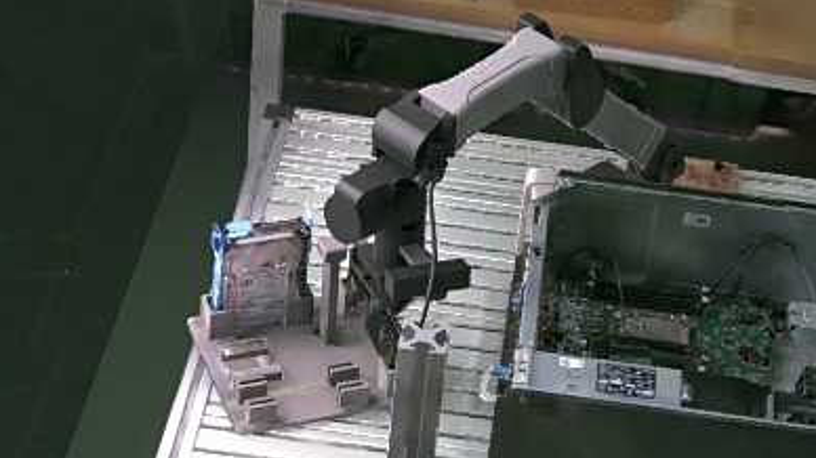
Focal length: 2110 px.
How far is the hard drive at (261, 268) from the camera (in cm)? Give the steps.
Physical span ≈ 10.9 cm
Opposite edges: (215, 268), (307, 268)
Span in pixels = 307 - 215 = 92 px
Distance from the camera = focal length * physical span / span in pixels = 2110 * 10.9 / 92 = 250.0 cm
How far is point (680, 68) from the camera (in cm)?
333.9
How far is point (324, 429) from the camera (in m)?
2.40
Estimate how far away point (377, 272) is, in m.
2.34
